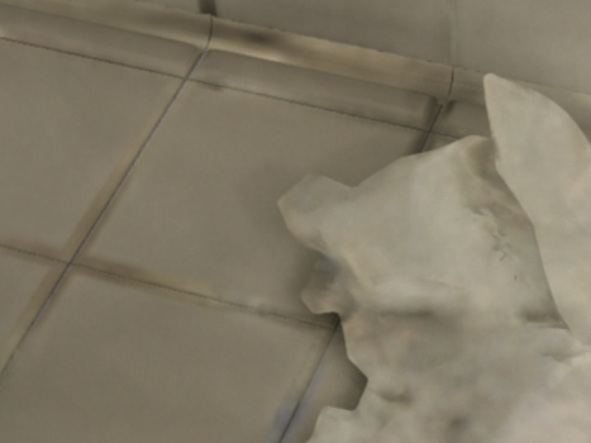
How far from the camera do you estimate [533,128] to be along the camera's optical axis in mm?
613

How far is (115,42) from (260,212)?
12.8cm

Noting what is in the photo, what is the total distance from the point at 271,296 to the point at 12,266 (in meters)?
0.106

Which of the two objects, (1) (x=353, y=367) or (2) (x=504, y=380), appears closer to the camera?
(2) (x=504, y=380)

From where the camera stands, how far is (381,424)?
0.568 meters

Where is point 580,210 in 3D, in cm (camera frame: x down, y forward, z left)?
(-0.4, 60.5, -10.7)

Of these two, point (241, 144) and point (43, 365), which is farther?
point (241, 144)

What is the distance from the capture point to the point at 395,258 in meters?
0.583

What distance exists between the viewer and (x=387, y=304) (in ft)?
1.963

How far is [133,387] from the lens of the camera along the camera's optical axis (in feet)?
1.985

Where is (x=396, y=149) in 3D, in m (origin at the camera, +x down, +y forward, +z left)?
(-0.030, 0.677, -0.042)

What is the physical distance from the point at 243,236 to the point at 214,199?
24 millimetres

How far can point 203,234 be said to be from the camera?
65.4 cm

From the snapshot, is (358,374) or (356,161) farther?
(356,161)

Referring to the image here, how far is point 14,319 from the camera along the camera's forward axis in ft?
2.075

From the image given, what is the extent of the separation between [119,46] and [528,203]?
22.7 cm

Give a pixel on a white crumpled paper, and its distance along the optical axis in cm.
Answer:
(439, 299), 59.1 cm

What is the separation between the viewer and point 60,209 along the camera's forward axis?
670 mm
